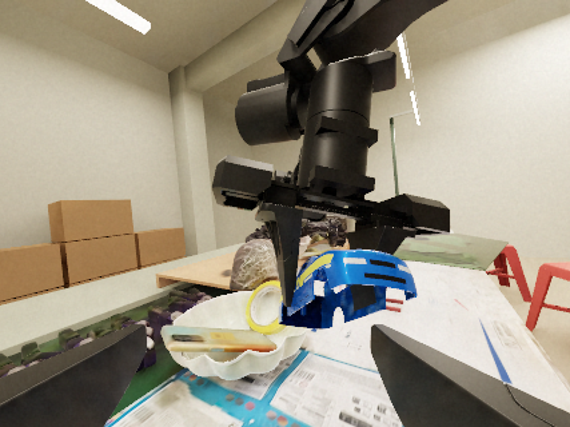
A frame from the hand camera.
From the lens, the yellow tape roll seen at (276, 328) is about 39.6cm away.
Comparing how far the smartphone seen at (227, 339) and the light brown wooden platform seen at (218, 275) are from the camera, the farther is the light brown wooden platform.
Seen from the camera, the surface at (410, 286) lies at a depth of 11.3cm.
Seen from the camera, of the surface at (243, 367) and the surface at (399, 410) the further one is the surface at (243, 367).
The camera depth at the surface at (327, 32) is 18.6cm.
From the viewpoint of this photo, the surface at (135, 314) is 58.2cm away.
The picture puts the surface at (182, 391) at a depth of 28.9cm.
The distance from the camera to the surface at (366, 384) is 28.6cm.
